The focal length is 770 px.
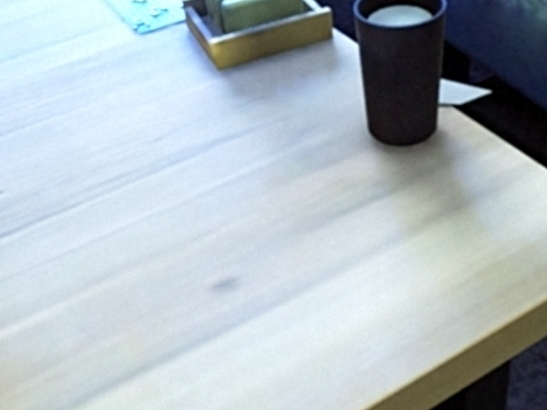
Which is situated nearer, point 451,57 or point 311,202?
point 311,202

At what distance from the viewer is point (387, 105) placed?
22.61 inches

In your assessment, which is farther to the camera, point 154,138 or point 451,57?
point 451,57

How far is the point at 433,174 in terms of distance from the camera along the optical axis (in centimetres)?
56.9

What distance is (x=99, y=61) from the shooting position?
0.767 m

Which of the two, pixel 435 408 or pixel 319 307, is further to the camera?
pixel 435 408

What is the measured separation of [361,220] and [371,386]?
0.141 metres

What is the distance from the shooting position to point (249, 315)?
0.484m

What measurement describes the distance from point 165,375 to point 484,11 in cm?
100.2

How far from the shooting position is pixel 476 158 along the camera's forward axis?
0.578 meters

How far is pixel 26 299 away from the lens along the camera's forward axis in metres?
0.521

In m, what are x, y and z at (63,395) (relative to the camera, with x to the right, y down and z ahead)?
(-0.121, 0.110, 0.456)

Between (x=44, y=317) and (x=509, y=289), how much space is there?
0.295m

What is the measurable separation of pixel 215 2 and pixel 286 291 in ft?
1.197

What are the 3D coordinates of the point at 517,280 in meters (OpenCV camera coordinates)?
(0.153, 0.048, 0.478)

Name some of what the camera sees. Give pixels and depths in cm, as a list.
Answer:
- dark cylinder [392, 83]: 55.9 cm
- wooden tray [243, 49]: 71.9 cm

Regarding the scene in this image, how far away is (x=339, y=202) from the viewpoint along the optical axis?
1.830 feet

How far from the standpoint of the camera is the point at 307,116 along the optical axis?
2.131ft
